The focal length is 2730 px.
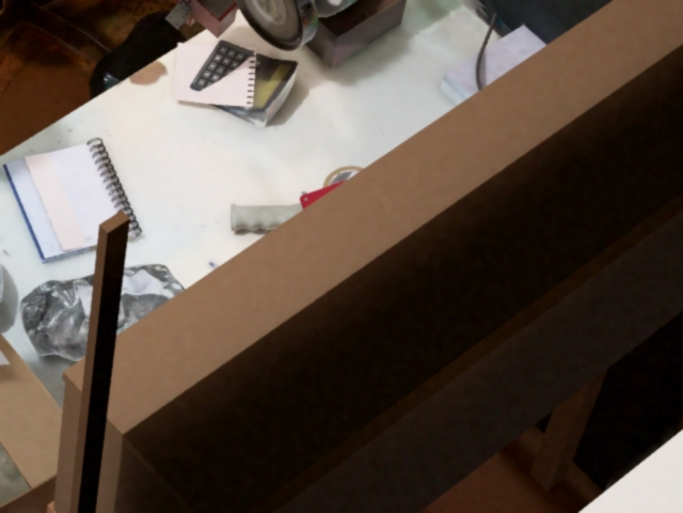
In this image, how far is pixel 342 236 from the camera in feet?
11.650

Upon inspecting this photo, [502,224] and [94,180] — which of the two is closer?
[502,224]

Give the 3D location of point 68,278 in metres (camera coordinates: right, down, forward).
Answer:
(-0.432, 0.035, 4.322)

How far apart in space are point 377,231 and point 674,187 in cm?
42.0

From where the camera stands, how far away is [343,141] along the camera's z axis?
4549 mm

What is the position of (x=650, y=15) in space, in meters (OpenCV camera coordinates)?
(0.434, -0.338, 3.839)

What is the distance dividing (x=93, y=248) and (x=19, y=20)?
137.9 centimetres

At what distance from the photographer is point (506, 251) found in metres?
3.572

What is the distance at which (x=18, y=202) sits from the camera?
437.5cm

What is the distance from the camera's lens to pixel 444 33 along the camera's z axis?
15.458 feet

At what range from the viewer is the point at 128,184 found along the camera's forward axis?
4441 mm

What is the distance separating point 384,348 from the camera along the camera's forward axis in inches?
136.23

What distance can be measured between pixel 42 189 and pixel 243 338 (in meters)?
1.033

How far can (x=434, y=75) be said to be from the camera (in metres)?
4.656

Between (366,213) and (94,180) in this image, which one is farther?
(94,180)

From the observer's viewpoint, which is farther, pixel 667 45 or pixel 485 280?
pixel 667 45

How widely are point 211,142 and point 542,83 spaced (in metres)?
0.914
